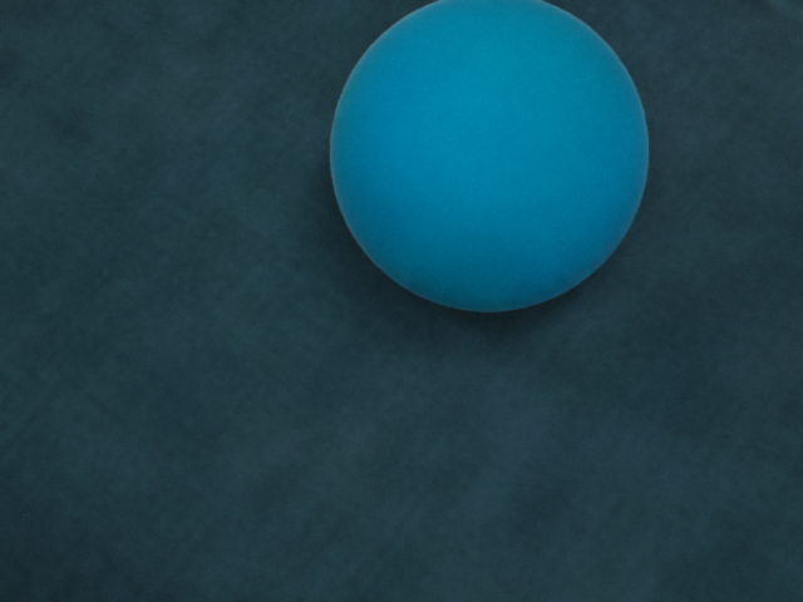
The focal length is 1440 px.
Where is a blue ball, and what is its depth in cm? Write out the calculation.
Location: (437, 119)
Opposite edges: (330, 156), (648, 156)
Span in pixels = 648 − 330 = 318 px
True span ≈ 6.2 cm
Distance from the camera = focal length × true span / span in pixels = 1440 × 6.2 / 318 = 28.1 cm
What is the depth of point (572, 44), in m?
0.274
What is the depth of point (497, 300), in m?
0.285
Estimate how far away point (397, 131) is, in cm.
27.0
